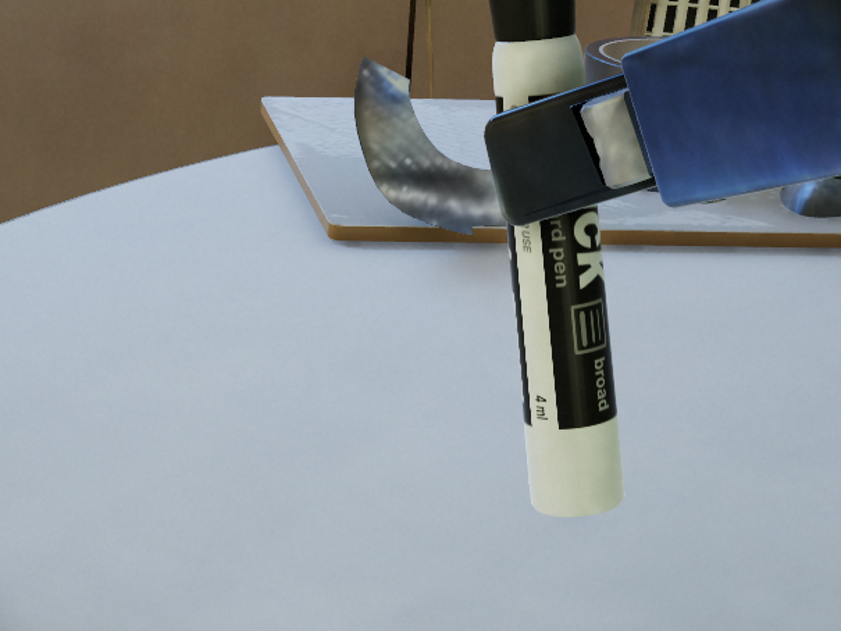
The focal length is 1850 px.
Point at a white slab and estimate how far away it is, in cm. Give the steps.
Pixel: (350, 164)
Edge pixels: (384, 66), (384, 241)
Apparent size = 241 - 66 = 175 px
Real size ~ 6.4 cm
Depth = focal length * real size / apparent size = 1850 * 6.4 / 175 = 67.7 cm
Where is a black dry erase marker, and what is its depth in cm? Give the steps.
Pixel: (558, 374)
Edge pixels: (518, 367), (611, 358)
Apparent size = sqrt((611 - 518)**2 + (367 - 358)**2) = 93 px
Real size ~ 1.8 cm
Depth = focal length * real size / apparent size = 1850 * 1.8 / 93 = 35.8 cm
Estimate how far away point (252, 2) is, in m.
1.801
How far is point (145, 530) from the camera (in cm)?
43.5
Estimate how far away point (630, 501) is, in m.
0.469
